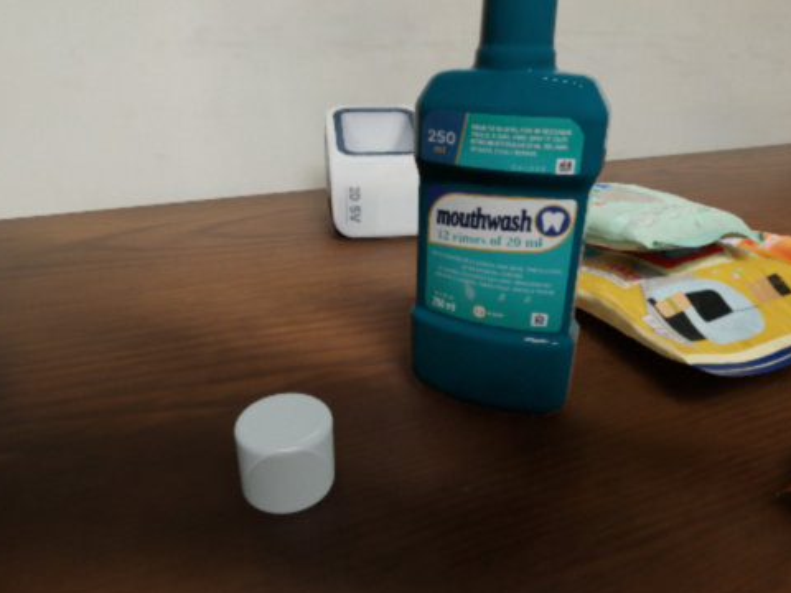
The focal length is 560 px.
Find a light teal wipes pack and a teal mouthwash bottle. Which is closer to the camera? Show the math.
Light teal wipes pack: at (643, 223), depth ≈ 29.1 cm
Teal mouthwash bottle: at (493, 247), depth ≈ 21.4 cm
Comparison: 21.4 < 29.1
Closer: teal mouthwash bottle
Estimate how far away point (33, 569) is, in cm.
16.9
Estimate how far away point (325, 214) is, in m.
0.508
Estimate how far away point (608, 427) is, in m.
0.234
